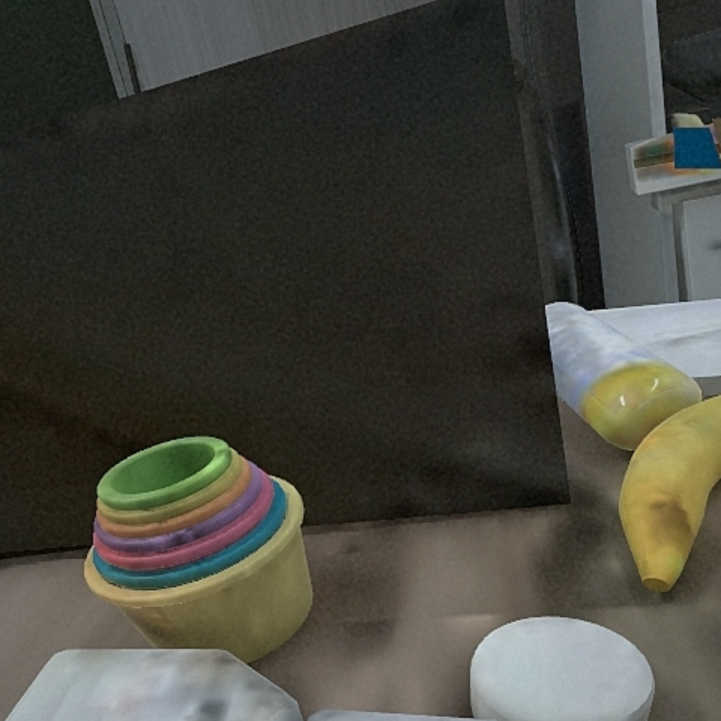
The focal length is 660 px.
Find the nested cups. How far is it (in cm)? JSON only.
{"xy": [218, 564], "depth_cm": 22.4}
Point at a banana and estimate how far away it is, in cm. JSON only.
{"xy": [702, 437], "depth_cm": 27.1}
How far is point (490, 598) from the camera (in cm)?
24.5
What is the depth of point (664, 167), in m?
1.05
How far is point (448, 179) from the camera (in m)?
0.27
